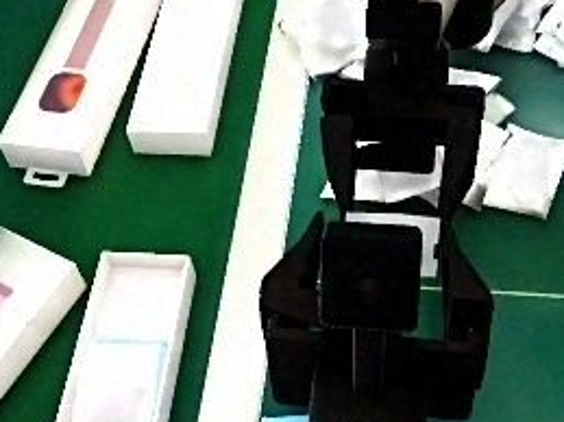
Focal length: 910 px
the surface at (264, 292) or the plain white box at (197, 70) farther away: The plain white box at (197, 70).
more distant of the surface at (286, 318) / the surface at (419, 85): The surface at (419, 85).
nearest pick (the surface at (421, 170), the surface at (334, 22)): The surface at (421, 170).
